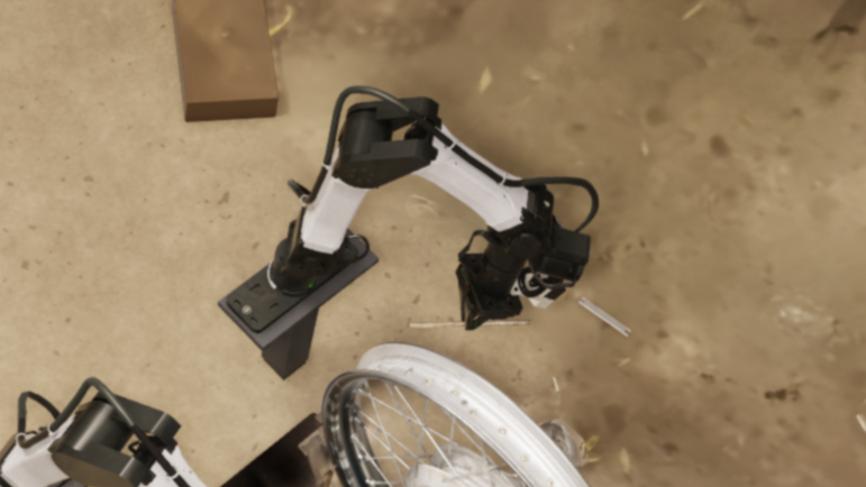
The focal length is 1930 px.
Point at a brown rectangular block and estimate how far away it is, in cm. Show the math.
Location: (212, 51)
Endpoints: (177, 57), (270, 46)
Apparent size = sqrt((270 - 177)^2 + (57 - 46)^2) = 94 px
Real size ≈ 15.3 cm
Depth = focal length * real size / apparent size = 1930 * 15.3 / 94 = 314.1 cm
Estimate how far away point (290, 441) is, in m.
2.877
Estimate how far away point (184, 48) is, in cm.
315.9
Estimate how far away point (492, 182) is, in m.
2.445
